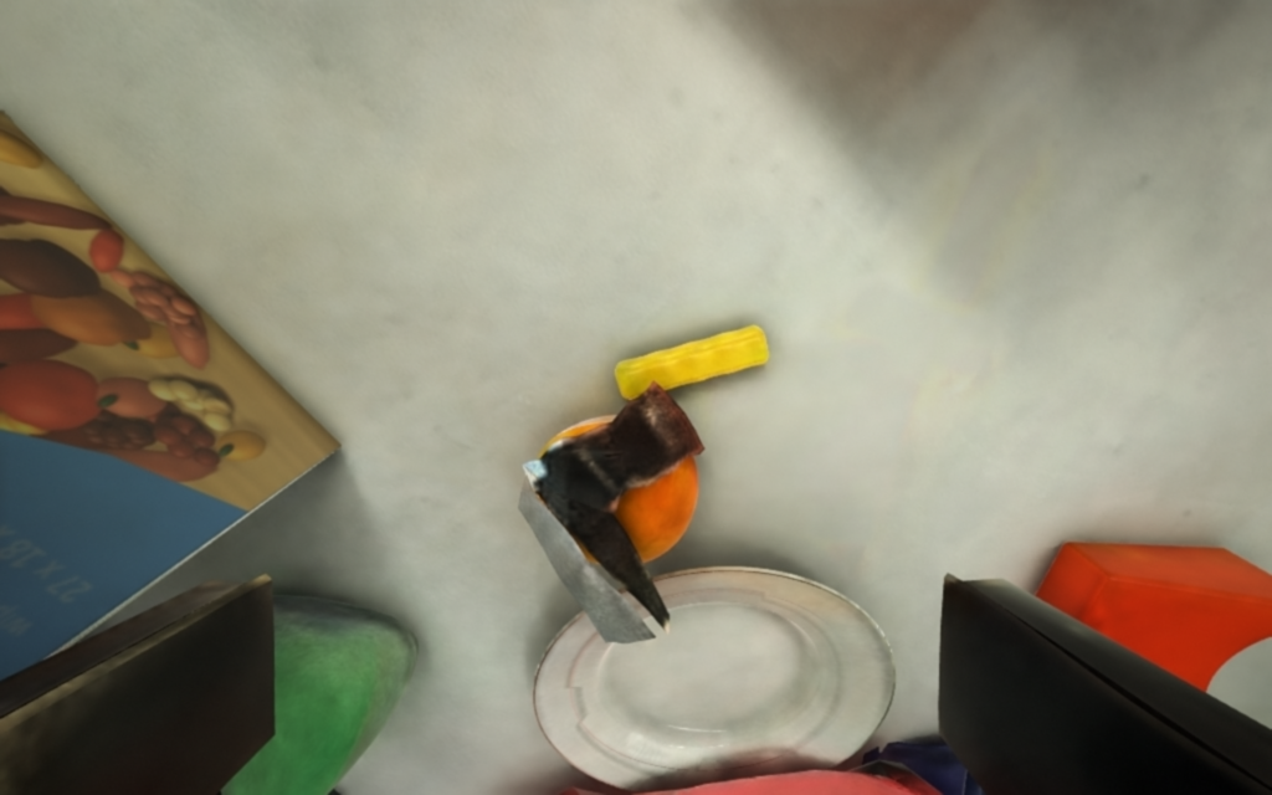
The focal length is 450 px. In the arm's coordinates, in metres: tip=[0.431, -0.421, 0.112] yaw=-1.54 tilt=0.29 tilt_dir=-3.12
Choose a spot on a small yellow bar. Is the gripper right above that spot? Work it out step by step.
Small yellow bar: pixel (703, 362)
Going straight down, the gripper lands at: (624, 419)
Error right in the image ≈ 0.026 m
Error up in the image ≈ 0.013 m
Image right, in the arm's axes = (cos(yaw), sin(yaw)) = (cos(-1.54), sin(-1.54)) = (0.031, -1.000)
Image up, in the arm's axes = (-sin(yaw), cos(yaw)) = (1.000, 0.031)
Move = error right · image right + error up · image up = 0.026 · (0.031, -1.000) + 0.013 · (1.000, 0.031) = (0.014, -0.026) m
Target = tip + move = (0.431, -0.421) + (0.014, -0.026) = (0.445, -0.447) m
Length of the move = √(0.014² + (-0.026)²) = 0.030 m
Lined up (within 0.02 m)? 0.030 ≥ 0.02, so no
